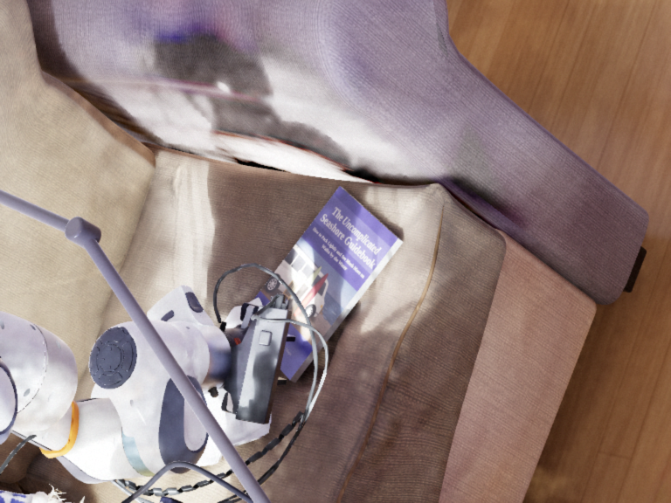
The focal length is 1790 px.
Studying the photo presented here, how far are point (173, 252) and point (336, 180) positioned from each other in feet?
0.966

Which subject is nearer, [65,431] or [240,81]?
[65,431]

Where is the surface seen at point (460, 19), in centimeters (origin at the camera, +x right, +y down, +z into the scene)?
(21.4, -39.9, 307.4)

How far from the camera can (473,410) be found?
239.4cm

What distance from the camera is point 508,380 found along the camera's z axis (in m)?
2.435

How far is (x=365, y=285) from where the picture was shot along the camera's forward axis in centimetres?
227.1

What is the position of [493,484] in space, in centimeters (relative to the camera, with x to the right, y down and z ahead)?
(21.6, 31.9, 244.4)

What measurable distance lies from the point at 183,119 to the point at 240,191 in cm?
15.0

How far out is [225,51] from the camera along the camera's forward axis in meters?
2.331

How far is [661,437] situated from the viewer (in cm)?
247.3

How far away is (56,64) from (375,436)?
818mm

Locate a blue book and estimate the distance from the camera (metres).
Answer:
(351, 267), 2.294 metres

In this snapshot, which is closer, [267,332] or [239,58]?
[267,332]

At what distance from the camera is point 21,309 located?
2.510 m

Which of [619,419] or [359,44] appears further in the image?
[619,419]

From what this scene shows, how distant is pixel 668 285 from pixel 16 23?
1003 millimetres

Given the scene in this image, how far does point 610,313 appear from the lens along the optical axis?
8.583ft

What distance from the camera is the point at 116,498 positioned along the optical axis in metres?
2.417
